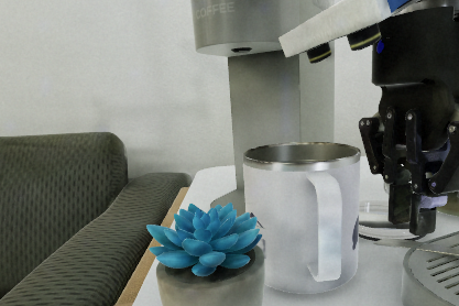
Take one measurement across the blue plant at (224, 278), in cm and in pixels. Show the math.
Actual span ≈ 5.6 cm
Opposite edges: (159, 294), (265, 269)
Span in pixels = √((265 − 159)² + (294 − 269)²) = 109 px
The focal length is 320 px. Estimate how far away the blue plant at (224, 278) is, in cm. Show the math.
Depth = focal length × actual span / span in pixels = 320 × 5.6 / 109 = 16.4 cm
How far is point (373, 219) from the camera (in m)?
0.336
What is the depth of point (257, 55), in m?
0.427
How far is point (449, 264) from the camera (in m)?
0.212
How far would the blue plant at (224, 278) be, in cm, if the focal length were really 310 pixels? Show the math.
Depth = focal length × actual span / span in pixels = 310 × 5.6 / 109 = 15.9 cm
